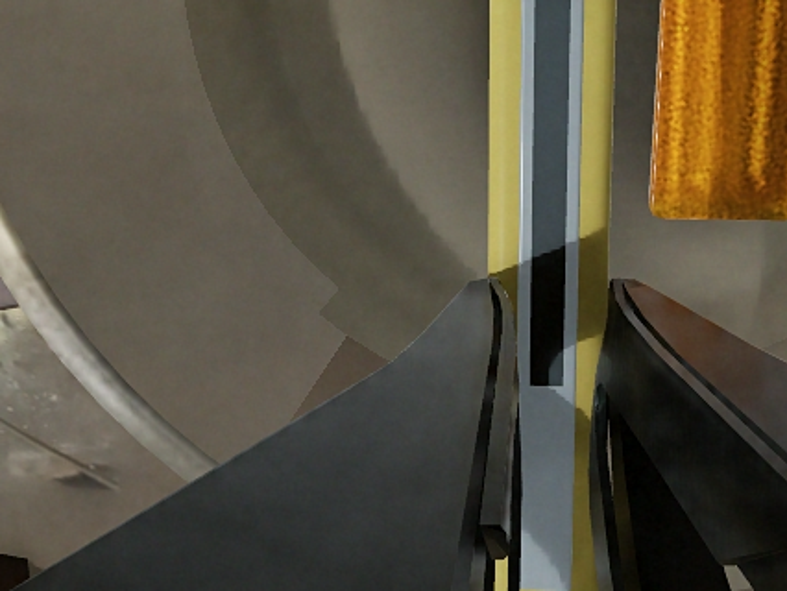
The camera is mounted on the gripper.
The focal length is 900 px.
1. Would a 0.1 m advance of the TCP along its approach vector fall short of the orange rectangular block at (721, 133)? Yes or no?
no
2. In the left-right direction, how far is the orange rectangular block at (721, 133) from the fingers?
3.1 cm to the right
